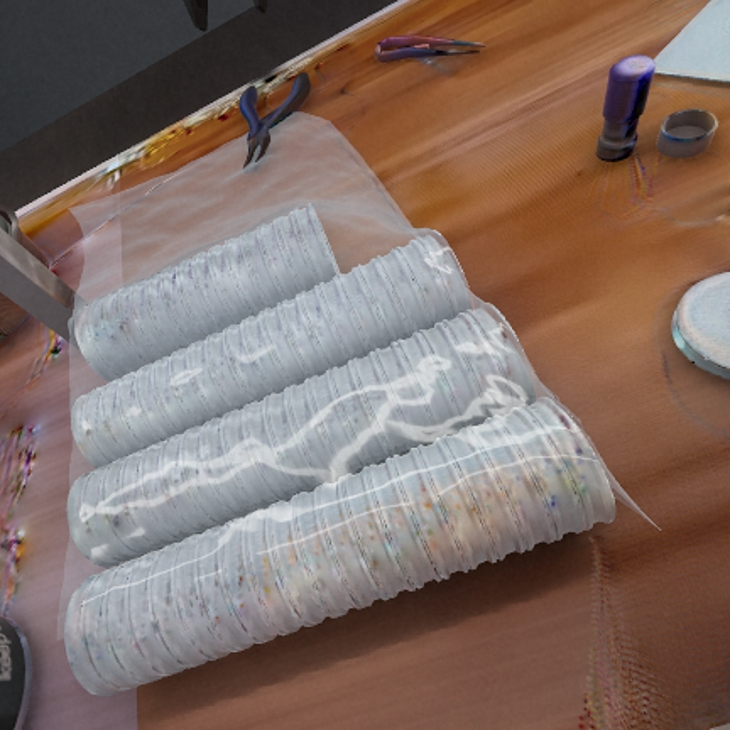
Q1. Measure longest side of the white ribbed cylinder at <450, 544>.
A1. Maybe 229 millimeters.

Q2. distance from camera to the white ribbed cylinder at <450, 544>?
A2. 185 millimeters, roughly.

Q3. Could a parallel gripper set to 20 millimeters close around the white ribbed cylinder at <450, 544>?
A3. no

